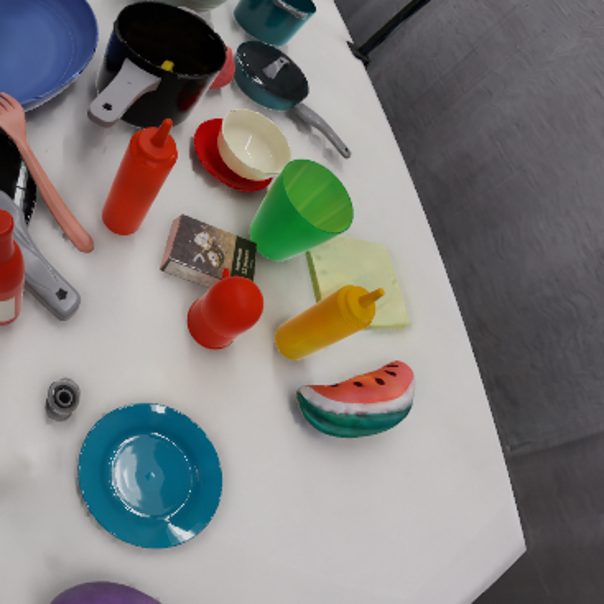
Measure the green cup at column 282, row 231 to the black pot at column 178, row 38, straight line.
242 mm
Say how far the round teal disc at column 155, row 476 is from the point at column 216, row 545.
66 mm
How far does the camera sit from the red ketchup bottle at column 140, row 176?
242 mm
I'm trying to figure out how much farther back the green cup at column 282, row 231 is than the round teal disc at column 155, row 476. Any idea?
86 mm
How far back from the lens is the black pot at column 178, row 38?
352 mm
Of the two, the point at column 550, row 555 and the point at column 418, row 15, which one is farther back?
The point at column 418, row 15
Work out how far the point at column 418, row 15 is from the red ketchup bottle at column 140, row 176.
1027 mm
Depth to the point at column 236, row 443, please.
296 mm
